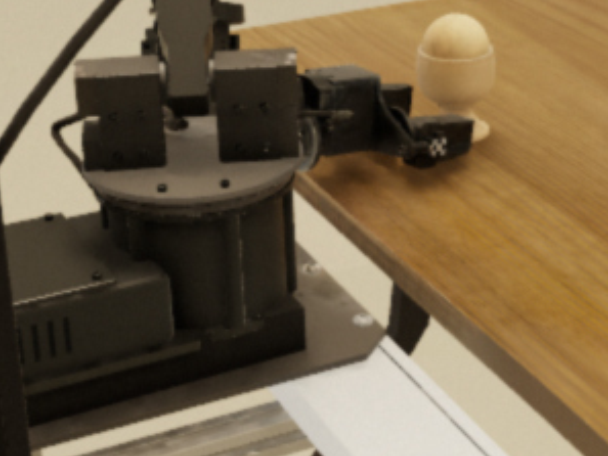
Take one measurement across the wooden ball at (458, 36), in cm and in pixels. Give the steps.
Actual size ≈ 3.9 cm
Edge pixels: (423, 36), (487, 36)
Size in pixels = 487 - 423 = 64 px
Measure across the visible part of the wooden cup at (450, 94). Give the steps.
Actual size ≈ 4.0 cm
Edge pixels: (423, 94), (488, 94)
Size in pixels = 488 - 423 = 65 px
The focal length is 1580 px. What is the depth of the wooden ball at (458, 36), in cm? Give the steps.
Depth = focal length × actual size / size in pixels = 1580 × 3.9 / 64 = 96.3 cm
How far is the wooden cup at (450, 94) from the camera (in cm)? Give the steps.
Depth = focal length × actual size / size in pixels = 1580 × 4.0 / 65 = 97.2 cm
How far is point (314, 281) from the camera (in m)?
0.84
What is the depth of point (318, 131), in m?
0.90
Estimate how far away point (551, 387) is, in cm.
72.5
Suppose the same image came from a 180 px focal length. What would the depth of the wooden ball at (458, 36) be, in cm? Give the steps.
Depth = focal length × actual size / size in pixels = 180 × 3.9 / 64 = 11.0 cm
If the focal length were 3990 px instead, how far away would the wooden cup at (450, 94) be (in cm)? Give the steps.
Depth = focal length × actual size / size in pixels = 3990 × 4.0 / 65 = 245.5 cm
